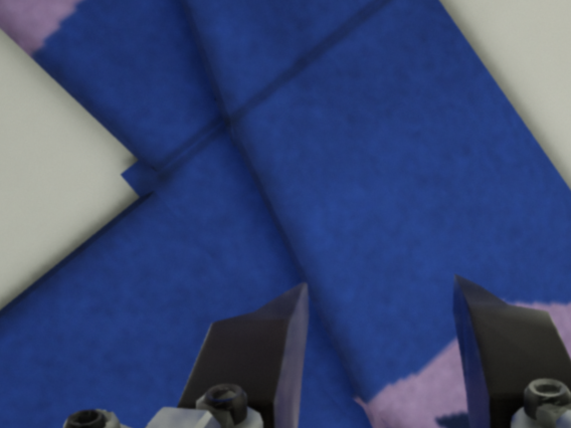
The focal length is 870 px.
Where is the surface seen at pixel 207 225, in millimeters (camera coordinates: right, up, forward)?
(-18, -3, 211)

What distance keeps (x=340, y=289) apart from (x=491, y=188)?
0.05 m

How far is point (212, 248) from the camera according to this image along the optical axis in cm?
21.2

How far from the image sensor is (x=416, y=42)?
0.691ft

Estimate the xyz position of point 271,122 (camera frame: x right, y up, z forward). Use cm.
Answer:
(-0.3, 2.2, 20.6)

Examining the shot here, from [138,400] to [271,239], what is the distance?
4.9cm

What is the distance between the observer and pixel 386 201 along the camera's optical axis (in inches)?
8.44

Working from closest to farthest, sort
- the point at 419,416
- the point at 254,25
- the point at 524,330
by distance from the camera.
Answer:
the point at 524,330 < the point at 254,25 < the point at 419,416

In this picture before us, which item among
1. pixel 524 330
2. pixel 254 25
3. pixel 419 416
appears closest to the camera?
pixel 524 330

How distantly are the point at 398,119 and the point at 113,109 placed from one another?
0.222ft

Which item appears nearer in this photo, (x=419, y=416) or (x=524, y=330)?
(x=524, y=330)

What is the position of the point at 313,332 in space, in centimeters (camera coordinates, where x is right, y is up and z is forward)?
(0.7, -2.9, 22.0)

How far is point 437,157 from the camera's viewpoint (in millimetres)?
216

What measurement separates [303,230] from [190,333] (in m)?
0.04

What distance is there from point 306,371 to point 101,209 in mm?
64

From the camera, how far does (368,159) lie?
212 mm

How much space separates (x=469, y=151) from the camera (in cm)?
21.7

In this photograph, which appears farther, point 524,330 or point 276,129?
point 276,129

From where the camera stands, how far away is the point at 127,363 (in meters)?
0.21

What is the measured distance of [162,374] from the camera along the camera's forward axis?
0.21 meters

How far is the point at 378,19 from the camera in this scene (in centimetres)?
20.8

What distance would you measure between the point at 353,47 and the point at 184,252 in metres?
0.06
